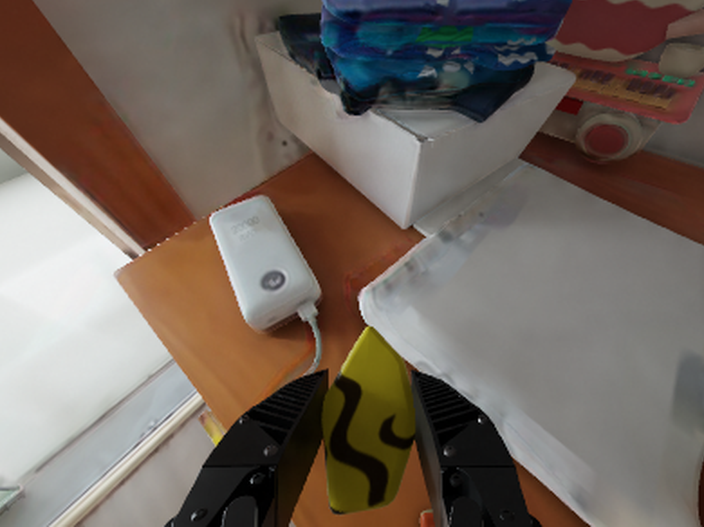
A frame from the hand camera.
[request] What's the actual width across the yellow faceted block located at (365, 459) in metres? Format: JSON
[reply] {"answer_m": 0.042}
